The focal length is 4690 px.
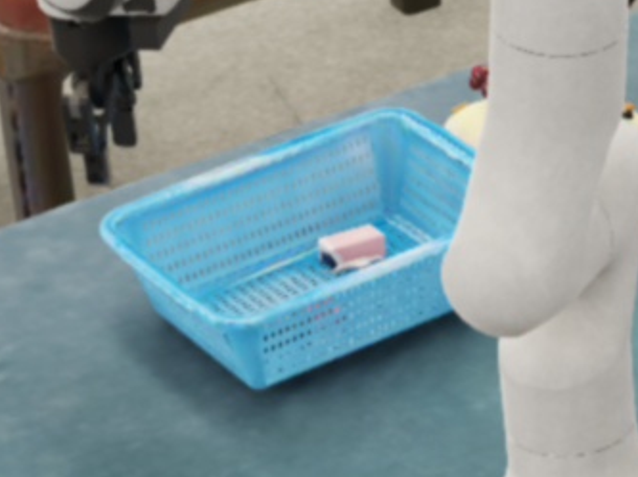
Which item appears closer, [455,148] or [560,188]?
[560,188]

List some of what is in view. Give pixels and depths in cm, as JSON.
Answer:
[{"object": "blue basket", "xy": [393, 125], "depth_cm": 454.4}]

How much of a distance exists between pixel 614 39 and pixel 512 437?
0.40m

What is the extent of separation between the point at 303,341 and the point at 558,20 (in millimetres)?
710

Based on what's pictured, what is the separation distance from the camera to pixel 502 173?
375.6 cm

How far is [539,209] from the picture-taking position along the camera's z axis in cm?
374.6

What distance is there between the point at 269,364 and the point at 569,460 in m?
0.48

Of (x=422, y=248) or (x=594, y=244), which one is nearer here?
(x=594, y=244)

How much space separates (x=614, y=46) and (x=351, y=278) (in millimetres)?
629

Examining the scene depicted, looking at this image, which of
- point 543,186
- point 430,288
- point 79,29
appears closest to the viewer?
point 543,186

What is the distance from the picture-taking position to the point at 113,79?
411.6 cm

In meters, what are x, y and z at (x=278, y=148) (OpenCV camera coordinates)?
(-0.039, -0.086, 4.502)

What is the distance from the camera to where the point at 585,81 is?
3712 millimetres

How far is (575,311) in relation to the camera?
12.739ft

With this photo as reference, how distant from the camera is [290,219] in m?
4.52

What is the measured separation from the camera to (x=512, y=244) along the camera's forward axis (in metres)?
3.74

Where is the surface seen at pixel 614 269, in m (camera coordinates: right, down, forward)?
(0.243, 0.025, 3.864)

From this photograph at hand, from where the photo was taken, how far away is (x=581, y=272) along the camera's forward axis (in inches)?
148.98
